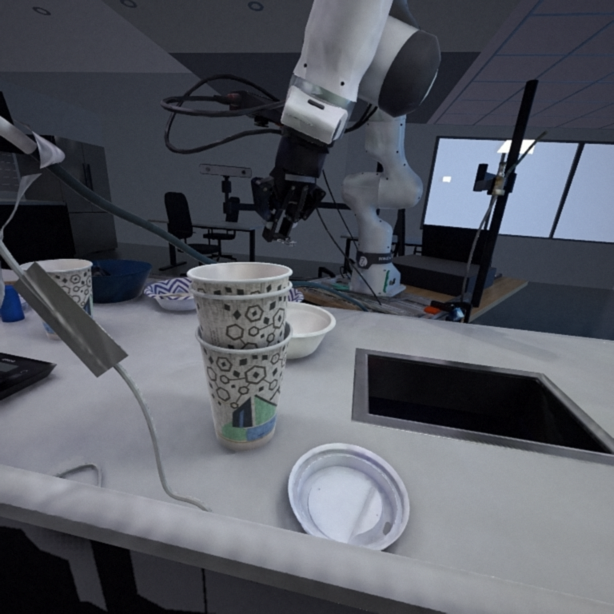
the white cup lid at x=329, y=499 distance to camera ... 244 millimeters
the surface at x=218, y=423 or the surface at x=29, y=285 nearer camera ... the surface at x=29, y=285
3D dist the surface at x=45, y=267 to the white cup lid at x=329, y=499 ... 542 millimeters
farther object (the surface at x=78, y=492 | the surface at x=45, y=267) ... the surface at x=45, y=267
distance camera to the surface at x=613, y=608 ... 104 millimeters
depth to the surface at x=179, y=535 ... 117 millimeters
est. distance the surface at x=613, y=608 to the surface at x=459, y=575 ... 51 millimeters
